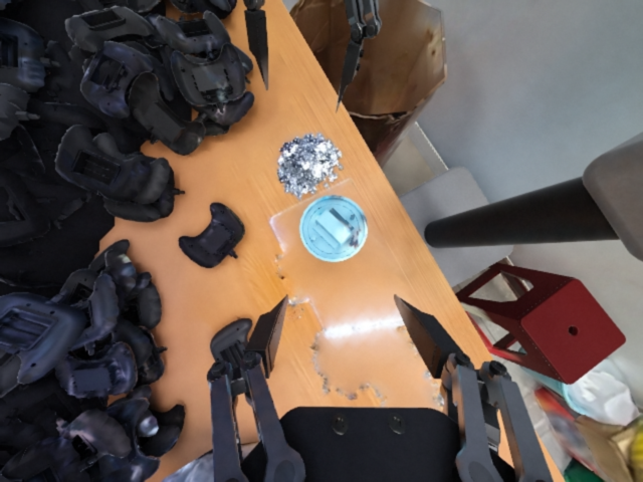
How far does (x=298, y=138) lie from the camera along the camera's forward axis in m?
0.397

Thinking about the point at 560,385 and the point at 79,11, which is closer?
the point at 79,11

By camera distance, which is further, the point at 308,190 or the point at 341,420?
the point at 308,190

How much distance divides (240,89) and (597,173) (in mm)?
616

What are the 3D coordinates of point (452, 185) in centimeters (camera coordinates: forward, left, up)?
(87.0, -60.7, 25.8)

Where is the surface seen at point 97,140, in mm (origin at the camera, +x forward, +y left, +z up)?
(312, 371, 167)

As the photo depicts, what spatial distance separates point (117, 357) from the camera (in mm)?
316

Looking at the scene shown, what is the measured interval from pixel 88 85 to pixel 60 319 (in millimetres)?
380

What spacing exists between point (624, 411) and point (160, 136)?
1846 millimetres

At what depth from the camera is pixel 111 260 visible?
33.8 cm

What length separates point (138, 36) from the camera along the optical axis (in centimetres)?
35.5

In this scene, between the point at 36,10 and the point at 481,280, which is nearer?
the point at 36,10

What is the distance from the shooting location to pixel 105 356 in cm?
30.7

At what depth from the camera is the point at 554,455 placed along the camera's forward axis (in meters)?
1.027

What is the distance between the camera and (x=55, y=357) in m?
0.261

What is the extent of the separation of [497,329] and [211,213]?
1.521 meters

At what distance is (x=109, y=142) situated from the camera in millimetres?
319
